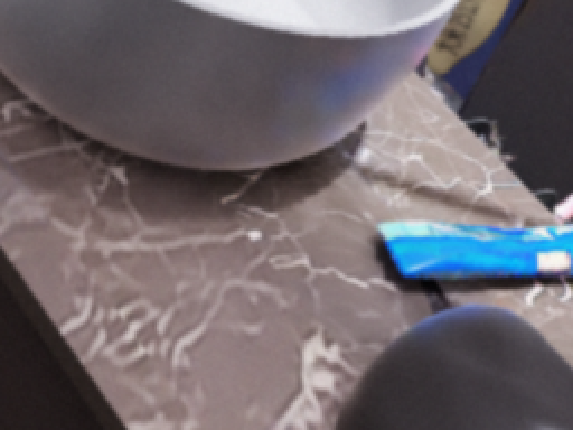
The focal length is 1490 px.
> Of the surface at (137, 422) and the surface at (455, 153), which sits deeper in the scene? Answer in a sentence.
The surface at (455, 153), it's more distant.
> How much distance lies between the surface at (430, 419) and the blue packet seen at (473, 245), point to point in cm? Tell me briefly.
About 17.5 centimetres.
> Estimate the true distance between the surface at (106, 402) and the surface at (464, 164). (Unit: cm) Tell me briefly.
Straight line: 33.8 centimetres.
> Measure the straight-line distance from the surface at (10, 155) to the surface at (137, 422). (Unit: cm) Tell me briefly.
Looks like 18.0 centimetres.
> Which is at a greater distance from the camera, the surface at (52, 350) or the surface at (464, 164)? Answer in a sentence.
The surface at (464, 164) is further.
